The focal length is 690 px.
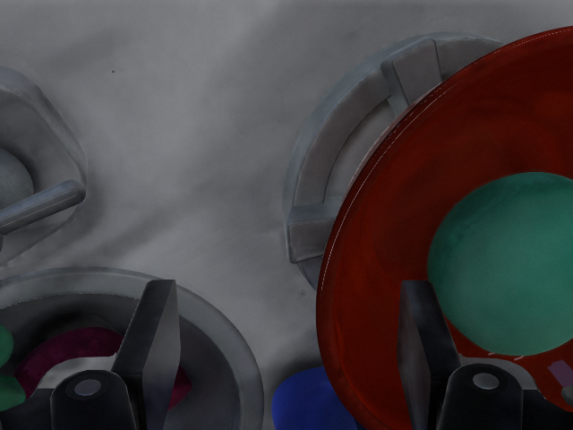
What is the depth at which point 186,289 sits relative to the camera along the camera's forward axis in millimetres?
279

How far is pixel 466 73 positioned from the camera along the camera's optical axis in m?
0.186

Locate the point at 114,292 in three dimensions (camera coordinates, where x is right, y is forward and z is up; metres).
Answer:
(-0.067, 0.269, -0.030)

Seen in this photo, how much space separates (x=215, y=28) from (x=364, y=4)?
56mm

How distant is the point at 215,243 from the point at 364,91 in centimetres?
8.4

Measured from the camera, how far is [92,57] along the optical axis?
0.762ft

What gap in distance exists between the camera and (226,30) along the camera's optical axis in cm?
24.2

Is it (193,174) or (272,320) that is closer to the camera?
(193,174)

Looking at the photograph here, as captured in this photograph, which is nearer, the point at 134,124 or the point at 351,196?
the point at 351,196

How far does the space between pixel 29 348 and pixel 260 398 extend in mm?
119

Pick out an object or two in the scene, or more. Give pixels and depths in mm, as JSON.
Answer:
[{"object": "green round toy", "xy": [543, 289], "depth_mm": 223}]

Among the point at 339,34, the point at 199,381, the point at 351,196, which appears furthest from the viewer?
the point at 199,381

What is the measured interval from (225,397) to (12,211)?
177 millimetres

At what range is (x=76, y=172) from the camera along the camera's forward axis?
228 mm

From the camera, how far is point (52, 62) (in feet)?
0.751

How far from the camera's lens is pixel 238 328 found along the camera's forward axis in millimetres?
295

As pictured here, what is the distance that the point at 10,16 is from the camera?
0.220 meters

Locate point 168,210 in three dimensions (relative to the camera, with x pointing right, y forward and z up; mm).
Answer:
(-45, 263, 2)
